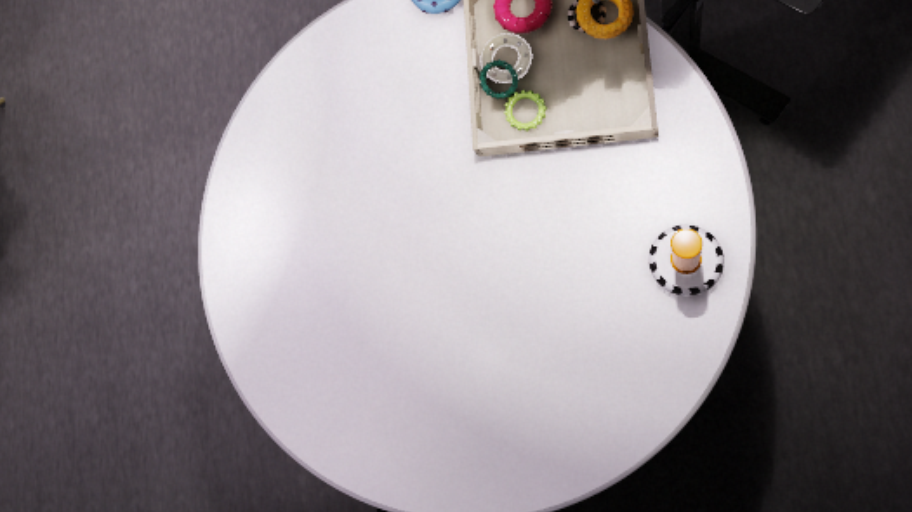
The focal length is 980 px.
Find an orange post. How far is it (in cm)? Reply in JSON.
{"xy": [683, 266], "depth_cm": 138.1}
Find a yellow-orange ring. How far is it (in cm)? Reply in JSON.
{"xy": [601, 30], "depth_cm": 154.4}
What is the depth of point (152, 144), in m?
3.02
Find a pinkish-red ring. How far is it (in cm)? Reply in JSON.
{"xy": [501, 4], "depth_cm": 160.5}
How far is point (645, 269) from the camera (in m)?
1.48
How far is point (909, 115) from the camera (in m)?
2.40
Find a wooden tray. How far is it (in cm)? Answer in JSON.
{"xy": [619, 78], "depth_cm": 154.9}
